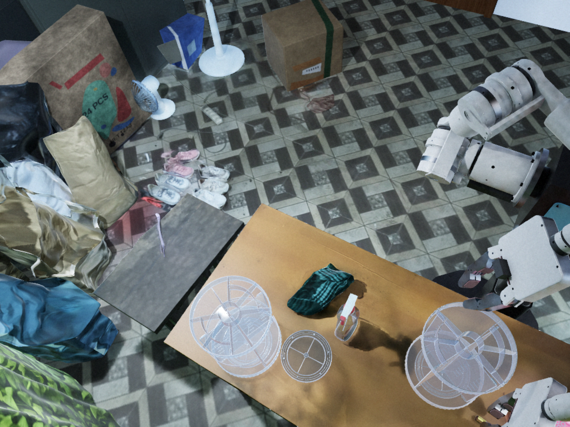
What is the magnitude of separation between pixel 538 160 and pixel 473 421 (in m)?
0.773

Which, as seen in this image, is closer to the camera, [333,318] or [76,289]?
[333,318]

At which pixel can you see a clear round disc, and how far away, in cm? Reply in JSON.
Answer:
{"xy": [313, 360], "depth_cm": 139.5}

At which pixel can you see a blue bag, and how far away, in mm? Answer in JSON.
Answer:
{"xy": [60, 304], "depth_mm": 2122}

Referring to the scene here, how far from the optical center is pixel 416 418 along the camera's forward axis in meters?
1.285

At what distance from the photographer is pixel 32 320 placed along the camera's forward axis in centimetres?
204.1

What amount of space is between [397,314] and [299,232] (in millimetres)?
463

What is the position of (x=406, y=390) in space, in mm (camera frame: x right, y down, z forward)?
(375, 545, 1328)

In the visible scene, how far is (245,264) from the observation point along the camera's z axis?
159.5 cm

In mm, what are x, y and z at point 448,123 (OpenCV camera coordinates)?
(458, -253, 1206)

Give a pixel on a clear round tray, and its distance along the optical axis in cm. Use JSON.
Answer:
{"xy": [472, 333], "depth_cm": 109.5}

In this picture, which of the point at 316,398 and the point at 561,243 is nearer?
the point at 561,243

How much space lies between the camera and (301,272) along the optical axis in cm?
156.0

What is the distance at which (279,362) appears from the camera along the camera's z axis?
55.16 inches

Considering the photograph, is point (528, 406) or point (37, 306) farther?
point (37, 306)

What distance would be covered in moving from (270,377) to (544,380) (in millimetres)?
764

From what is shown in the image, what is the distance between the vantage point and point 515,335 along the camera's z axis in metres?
1.385

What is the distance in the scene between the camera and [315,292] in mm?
1464

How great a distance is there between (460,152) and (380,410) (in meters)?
0.802

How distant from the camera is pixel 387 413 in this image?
1.298 metres

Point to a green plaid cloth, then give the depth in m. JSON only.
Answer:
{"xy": [328, 278], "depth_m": 1.474}
